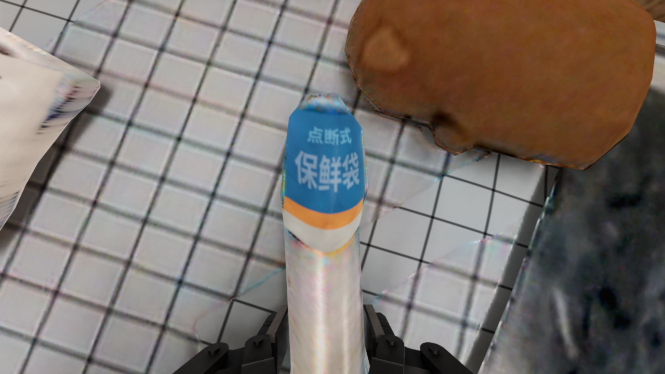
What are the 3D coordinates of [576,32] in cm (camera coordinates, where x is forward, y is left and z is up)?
(9.7, -11.7, 7.4)

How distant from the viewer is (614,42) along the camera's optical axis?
3.78 inches

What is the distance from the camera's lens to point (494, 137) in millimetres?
133

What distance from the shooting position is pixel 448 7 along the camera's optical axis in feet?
0.333

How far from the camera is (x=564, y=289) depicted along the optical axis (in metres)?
0.147

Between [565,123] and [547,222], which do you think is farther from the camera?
[547,222]

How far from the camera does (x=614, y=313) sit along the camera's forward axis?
0.460 feet

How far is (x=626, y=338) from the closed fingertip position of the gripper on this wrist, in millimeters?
206

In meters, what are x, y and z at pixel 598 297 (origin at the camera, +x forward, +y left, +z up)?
(0.142, -0.188, -0.078)

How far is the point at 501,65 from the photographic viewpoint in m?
0.106

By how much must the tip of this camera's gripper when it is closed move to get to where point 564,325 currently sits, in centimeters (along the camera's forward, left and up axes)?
(0.4, -16.8, -0.6)

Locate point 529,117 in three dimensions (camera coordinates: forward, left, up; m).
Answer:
(0.118, -0.115, 0.041)

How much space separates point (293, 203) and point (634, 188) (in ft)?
0.827

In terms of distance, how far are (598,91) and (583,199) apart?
0.098 m

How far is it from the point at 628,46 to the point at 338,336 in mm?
203

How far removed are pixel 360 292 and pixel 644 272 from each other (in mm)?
206

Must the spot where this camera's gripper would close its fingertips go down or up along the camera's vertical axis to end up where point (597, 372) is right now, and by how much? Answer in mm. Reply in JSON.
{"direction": "down", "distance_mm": 32}

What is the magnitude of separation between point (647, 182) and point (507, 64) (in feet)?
0.535

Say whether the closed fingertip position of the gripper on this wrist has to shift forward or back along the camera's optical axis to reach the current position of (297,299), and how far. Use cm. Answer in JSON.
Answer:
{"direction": "back", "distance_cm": 1.8}

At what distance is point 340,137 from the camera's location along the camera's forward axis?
11.9cm

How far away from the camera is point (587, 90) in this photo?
0.344ft

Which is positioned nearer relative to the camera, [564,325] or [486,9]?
[486,9]

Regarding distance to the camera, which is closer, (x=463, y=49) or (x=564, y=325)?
(x=463, y=49)

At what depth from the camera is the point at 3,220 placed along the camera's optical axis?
15.9 centimetres

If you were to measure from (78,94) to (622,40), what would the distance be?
1.131ft
